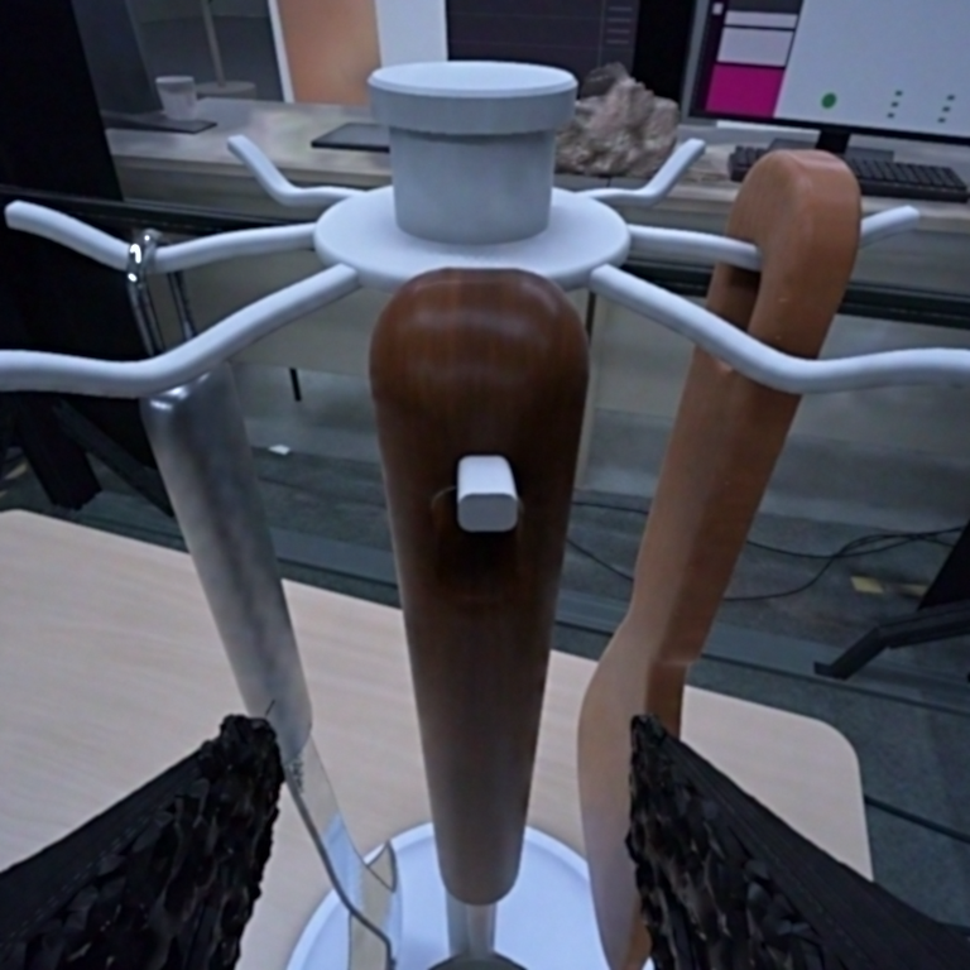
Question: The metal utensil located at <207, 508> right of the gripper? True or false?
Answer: False.

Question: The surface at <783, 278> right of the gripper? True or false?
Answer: True.

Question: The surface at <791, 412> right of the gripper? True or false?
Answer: True.

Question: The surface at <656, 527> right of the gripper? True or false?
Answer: True.

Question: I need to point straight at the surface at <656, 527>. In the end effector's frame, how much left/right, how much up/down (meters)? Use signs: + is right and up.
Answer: (0.040, 0.015)

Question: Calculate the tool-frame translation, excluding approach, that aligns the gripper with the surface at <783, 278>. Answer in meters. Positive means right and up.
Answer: (0.042, 0.065)

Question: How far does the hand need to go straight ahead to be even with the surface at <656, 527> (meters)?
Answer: 0.046

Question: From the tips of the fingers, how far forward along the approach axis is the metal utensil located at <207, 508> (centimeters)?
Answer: 2.2

